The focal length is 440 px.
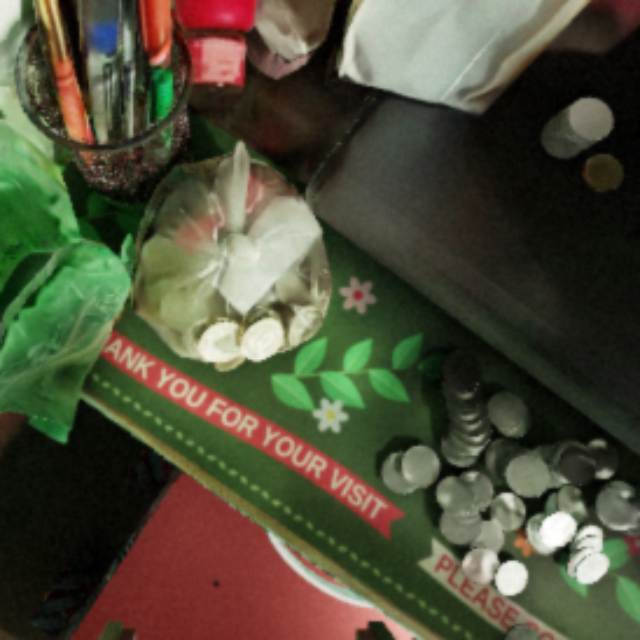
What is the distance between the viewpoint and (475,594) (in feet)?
0.979

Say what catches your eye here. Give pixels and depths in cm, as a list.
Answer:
- white paper packet (463, 5): 22.6 cm
- green mat (367, 402): 29.2 cm

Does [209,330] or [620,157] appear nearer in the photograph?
[209,330]

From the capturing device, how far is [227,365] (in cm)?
25.9

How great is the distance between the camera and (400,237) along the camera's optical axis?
11.20 inches

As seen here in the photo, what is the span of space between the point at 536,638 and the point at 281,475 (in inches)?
6.85

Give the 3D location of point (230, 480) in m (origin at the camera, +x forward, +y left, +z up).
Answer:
(0.264, 0.065, -0.099)

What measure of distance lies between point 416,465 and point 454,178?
0.174 metres

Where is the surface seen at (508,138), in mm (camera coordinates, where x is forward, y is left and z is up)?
(302, -98, 109)

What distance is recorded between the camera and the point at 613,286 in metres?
0.308

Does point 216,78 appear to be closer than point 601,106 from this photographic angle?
Yes

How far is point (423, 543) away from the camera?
0.962 ft

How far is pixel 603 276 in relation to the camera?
307mm

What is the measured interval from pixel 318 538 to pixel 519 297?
0.608 ft

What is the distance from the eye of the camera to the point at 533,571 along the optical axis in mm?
310

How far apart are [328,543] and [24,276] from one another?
236 mm

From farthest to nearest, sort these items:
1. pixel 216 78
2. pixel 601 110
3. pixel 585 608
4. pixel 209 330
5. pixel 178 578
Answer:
pixel 178 578 > pixel 585 608 > pixel 601 110 > pixel 216 78 > pixel 209 330

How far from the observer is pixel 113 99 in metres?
0.197
